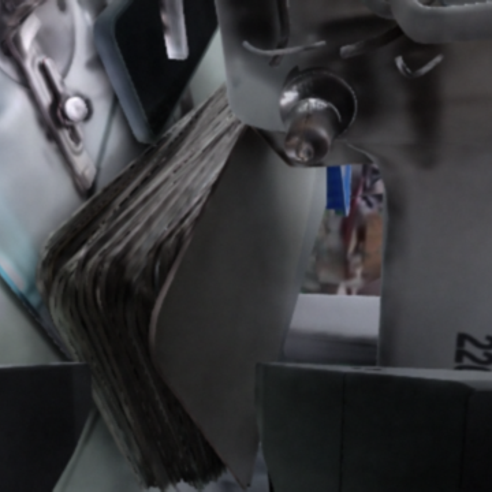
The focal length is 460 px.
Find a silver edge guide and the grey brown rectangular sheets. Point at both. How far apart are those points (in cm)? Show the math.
Silver edge guide: at (67, 115), depth: about 20.3 cm
Grey brown rectangular sheets: at (252, 271), depth: about 20.5 cm
Difference across the image: about 10.7 cm
Depth difference = 20.5 - 20.3 = 0.2 cm
Distance = sqrt(difference across the image^2 + depth difference^2) = sqrt(10.7^2 + 0.2^2) = 10.7 cm
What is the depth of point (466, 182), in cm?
14.3
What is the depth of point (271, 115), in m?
0.152
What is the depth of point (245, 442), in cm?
21.2
